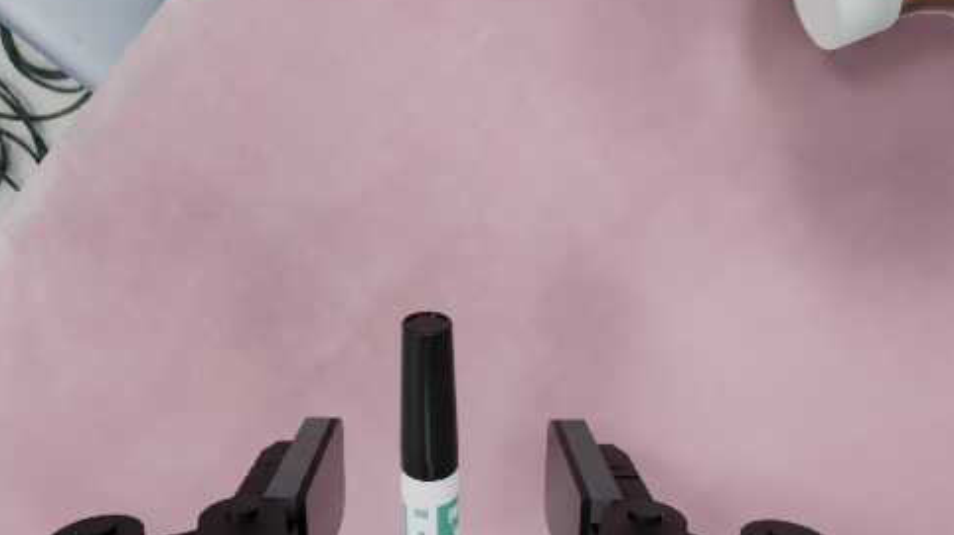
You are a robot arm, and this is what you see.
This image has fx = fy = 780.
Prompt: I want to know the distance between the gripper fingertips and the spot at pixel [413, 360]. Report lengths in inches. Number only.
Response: 1.7

